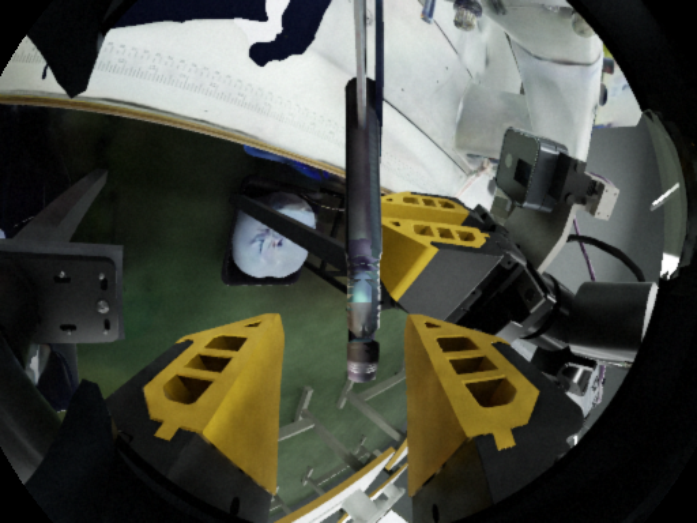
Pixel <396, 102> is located 317 millimeters from the end effector's fingertips.
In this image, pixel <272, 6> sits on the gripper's left.
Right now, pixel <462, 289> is 66 millimeters from the gripper tips.
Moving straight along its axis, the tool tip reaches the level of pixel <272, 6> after 179 millimeters.
